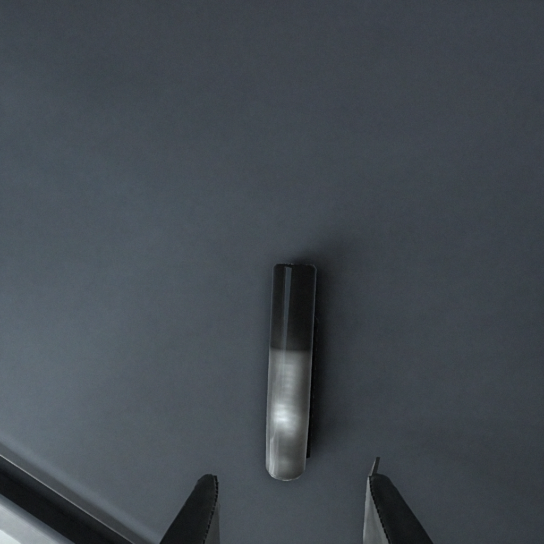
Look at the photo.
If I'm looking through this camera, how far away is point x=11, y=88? 0.128 m
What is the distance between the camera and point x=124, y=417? 0.129 m
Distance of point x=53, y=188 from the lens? 0.128 m
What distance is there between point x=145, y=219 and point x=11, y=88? 0.054 m
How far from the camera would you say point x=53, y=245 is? 0.129 m
